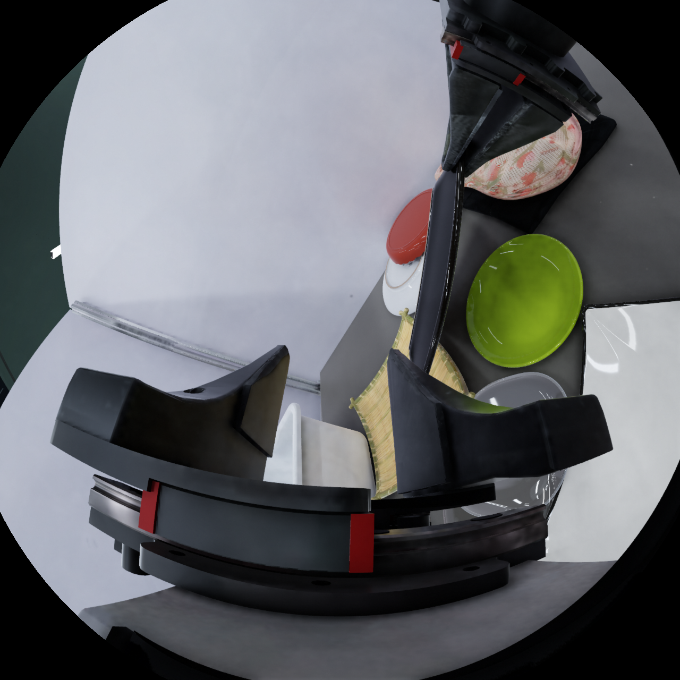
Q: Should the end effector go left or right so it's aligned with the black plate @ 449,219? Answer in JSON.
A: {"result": "right"}
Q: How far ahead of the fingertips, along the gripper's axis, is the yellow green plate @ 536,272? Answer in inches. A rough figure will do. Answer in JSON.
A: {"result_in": 4}
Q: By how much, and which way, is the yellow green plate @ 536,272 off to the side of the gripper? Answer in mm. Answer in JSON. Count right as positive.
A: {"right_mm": 211}
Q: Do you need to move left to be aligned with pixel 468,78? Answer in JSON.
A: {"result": false}
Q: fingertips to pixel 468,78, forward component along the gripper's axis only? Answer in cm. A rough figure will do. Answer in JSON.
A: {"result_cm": 4}
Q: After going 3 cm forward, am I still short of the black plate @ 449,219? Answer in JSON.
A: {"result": true}
